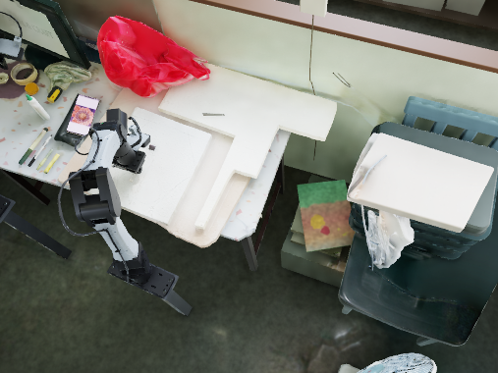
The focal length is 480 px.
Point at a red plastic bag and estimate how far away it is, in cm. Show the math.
Location: (155, 69)
Opposite edges: (98, 37), (183, 83)
Apparent span = √((183 − 98)² + (83 − 37)²) = 97 px
Real span ≈ 31.5 cm
Depth = focal length × real span ÷ apparent span = 480 × 31.5 ÷ 97 = 155.9 cm
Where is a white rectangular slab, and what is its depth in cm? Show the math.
Location: (445, 179)
Opposite edges: (360, 165), (477, 201)
Apparent span = √((477 − 360)² + (201 − 165)²) = 122 px
Real span ≈ 35.3 cm
Depth = focal length × real span ÷ apparent span = 480 × 35.3 ÷ 122 = 138.9 cm
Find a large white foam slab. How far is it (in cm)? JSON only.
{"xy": [257, 100], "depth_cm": 167.9}
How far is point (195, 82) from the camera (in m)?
1.71
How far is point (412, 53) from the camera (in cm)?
140.4
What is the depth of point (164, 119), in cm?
165.2
